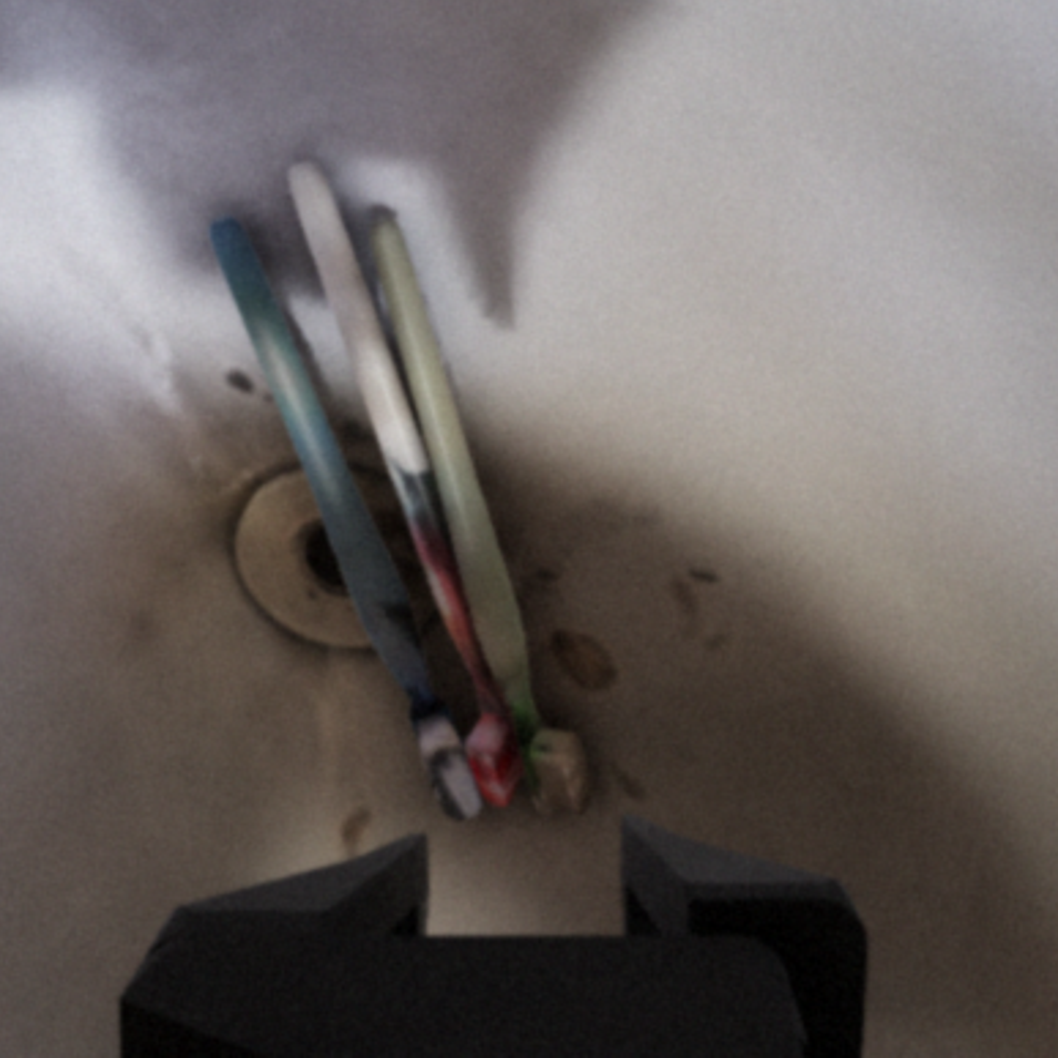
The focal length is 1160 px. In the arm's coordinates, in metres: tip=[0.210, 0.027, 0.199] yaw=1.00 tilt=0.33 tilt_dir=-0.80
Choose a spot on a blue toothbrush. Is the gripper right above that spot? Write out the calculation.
Blue toothbrush: pixel (299, 405)
Spot straight below the gripper: (569, 525)
Error right in the picture ~ -0.062 m
Error up in the picture ~ 0.041 m
Picture right, in the arm's axes = (cos(yaw), sin(yaw)) = (cos(1.00), sin(1.00)) = (0.540, 0.841)
Picture up, in the arm's axes = (-sin(yaw), cos(yaw)) = (-0.841, 0.540)
Move = error right * picture right + error up * picture up = -0.062 * (0.540, 0.841) + 0.041 * (-0.841, 0.540) = (-0.068, -0.030) m
New position = tip + move = (0.210, 0.027) + (-0.068, -0.030) = (0.142, -0.003) m
Distance to move = sqrt((-0.068)**2 + (-0.030)**2) = 0.074 m
Lined up (within 0.02 m)? 0.074 >= 0.02, so no
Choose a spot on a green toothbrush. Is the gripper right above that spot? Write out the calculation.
Green toothbrush: pixel (490, 586)
Spot straight below the gripper: (569, 525)
Error right in the picture ~ -0.018 m
Error up in the picture ~ -0.007 m
Picture right, in the arm's axes = (cos(yaw), sin(yaw)) = (cos(1.00), sin(1.00)) = (0.540, 0.841)
Picture up, in the arm's axes = (-sin(yaw), cos(yaw)) = (-0.841, 0.540)
Move = error right * picture right + error up * picture up = -0.018 * (0.540, 0.841) + (-0.007) * (-0.841, 0.540) = (-0.004, -0.019) m
New position = tip + move = (0.210, 0.027) + (-0.004, -0.019) = (0.206, 0.008) m
Distance to move = sqrt((-0.004)**2 + (-0.019)**2) = 0.019 m
Lined up (within 0.02 m)? 0.019 < 0.02, so yes
